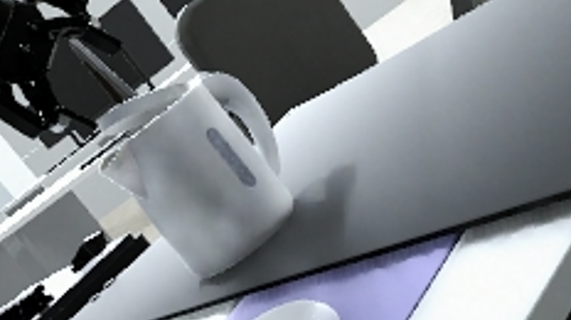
breadth of the white kettle at (212, 166)	18.1 centimeters
the purple mat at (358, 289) or the white kettle at (212, 166) farther away	the white kettle
